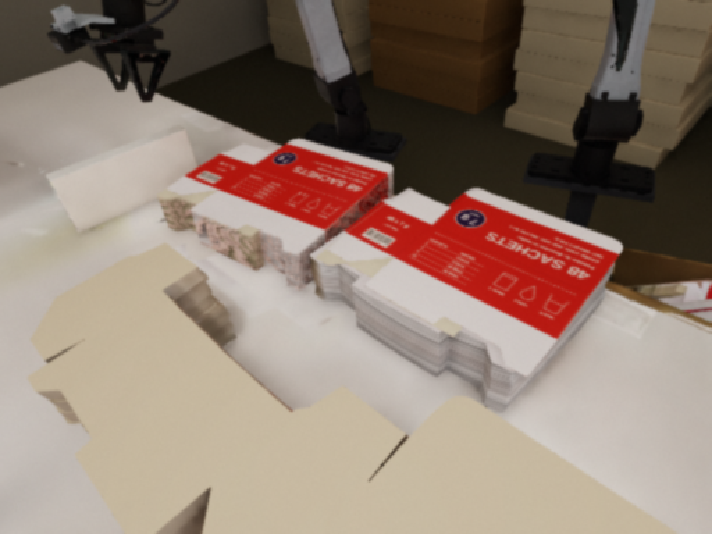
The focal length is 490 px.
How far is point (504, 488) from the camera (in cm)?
36.6
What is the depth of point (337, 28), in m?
0.857
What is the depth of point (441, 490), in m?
0.369
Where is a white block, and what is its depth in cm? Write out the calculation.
Location: (148, 162)
Edges: (61, 203), (193, 153)
Apparent span = √((193 - 61)² + (203 - 153)²) = 141 px
Physical span ≈ 24.3 cm
Depth = focal length · physical span / apparent span = 490 · 24.3 / 141 = 84.4 cm
